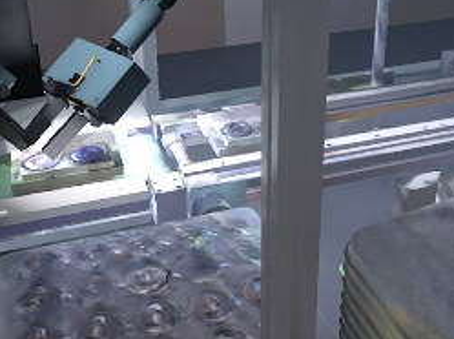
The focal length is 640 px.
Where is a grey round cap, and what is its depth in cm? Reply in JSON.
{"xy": [150, 283], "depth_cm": 70.9}
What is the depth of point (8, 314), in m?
0.667
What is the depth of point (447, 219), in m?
0.552
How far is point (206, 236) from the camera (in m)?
0.786
